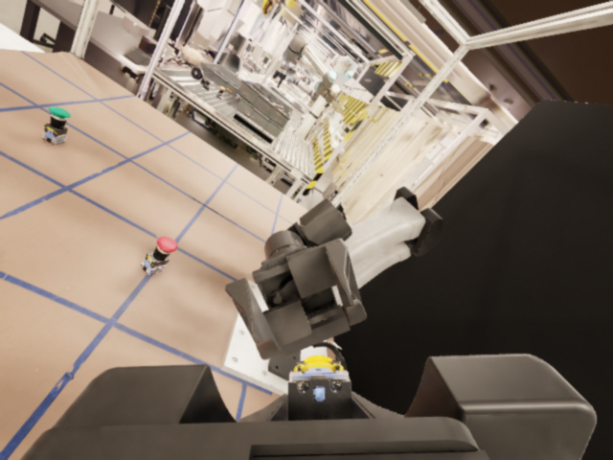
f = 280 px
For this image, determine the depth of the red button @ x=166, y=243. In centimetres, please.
approximately 54.6cm

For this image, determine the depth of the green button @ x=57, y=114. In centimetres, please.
approximately 64.0cm

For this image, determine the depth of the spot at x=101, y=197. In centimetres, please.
approximately 64.3cm

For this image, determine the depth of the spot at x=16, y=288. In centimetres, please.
approximately 41.3cm

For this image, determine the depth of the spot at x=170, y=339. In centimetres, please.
approximately 49.8cm

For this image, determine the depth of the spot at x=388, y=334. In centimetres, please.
approximately 123.3cm

